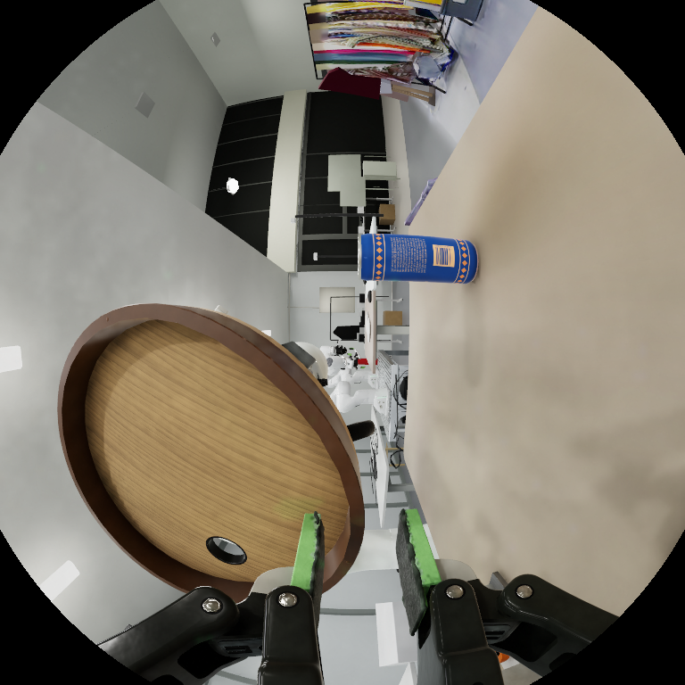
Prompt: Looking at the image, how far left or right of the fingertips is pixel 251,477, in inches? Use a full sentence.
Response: The side-to-side move that centers the gripper on pixel 251,477 is 2.0 in left.

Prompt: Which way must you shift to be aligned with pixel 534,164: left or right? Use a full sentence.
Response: From the hand's current position, pixel 534,164 is to the right.

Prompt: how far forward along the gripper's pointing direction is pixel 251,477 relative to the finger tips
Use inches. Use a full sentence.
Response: Measured along the approach axis, the fingertips are short of pixel 251,477 by 0.8 in.

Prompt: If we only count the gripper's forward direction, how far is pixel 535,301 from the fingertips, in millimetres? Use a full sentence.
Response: Depth-wise, along the approach, pixel 535,301 lies in front of the fingers by 85 mm.

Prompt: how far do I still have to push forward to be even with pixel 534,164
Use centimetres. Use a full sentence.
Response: Depth-wise, along the approach, pixel 534,164 lies in front of the fingers by 6.1 cm.

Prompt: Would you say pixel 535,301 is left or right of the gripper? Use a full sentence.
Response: To center on pixel 535,301, the arm must translate right.

